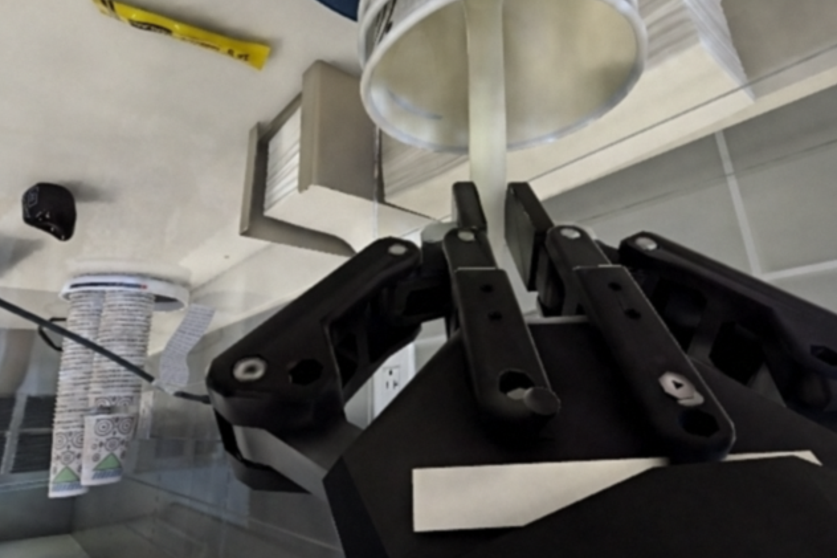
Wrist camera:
In camera coordinates, the napkin holder located at x=342, y=114 has a depth of 38.1 centimeters.
Measured sideways from the fingers, the position of the napkin holder located at x=342, y=114 is 7.9 centimeters left.
